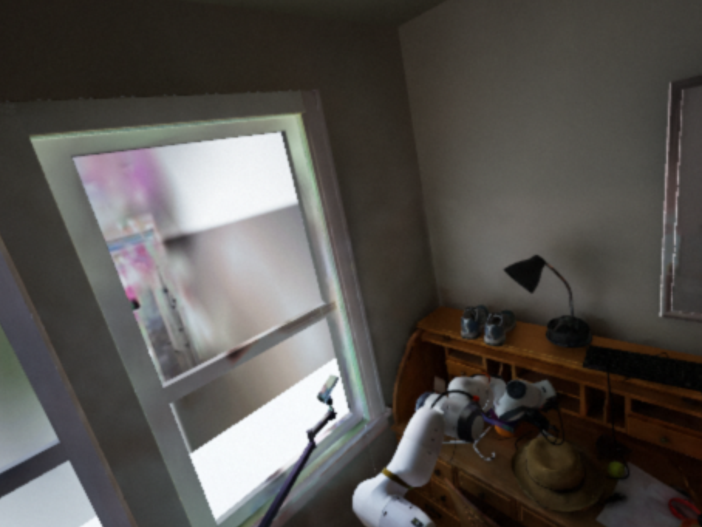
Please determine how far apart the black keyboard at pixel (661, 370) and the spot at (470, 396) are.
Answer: 0.674m
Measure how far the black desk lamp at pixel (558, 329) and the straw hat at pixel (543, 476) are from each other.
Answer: 0.551m
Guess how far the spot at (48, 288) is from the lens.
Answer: 0.930m
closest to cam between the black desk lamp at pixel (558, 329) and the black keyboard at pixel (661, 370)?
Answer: the black keyboard
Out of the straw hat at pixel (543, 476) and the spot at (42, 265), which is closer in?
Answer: the spot at (42, 265)
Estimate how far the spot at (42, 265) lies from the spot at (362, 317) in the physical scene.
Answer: 1.146m
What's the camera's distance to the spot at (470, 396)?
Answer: 1.123m
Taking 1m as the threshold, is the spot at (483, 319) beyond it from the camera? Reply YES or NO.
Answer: YES
